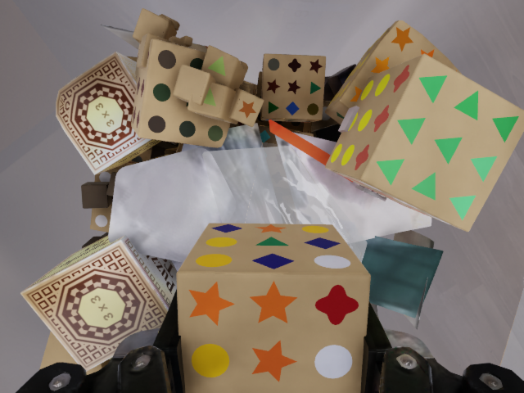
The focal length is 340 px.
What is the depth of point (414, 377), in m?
0.083
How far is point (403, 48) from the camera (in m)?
0.187
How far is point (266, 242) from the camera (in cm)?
12.3
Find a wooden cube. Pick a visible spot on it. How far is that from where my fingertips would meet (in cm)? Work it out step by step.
Where the fingertips would meet: at (269, 294), depth: about 13.7 cm
Wooden cube: at (427, 141), depth: about 13.9 cm
Forward = object depth - fingertip depth = 13.9 - 13.7 = 0.2 cm
Right of the fingertips: about 6.5 cm
Down from the fingertips: about -6.3 cm
Straight-line distance = sqrt(forward^2 + right^2 + down^2) = sqrt(0.2^2 + 6.5^2 + (-6.3)^2) = 9.1 cm
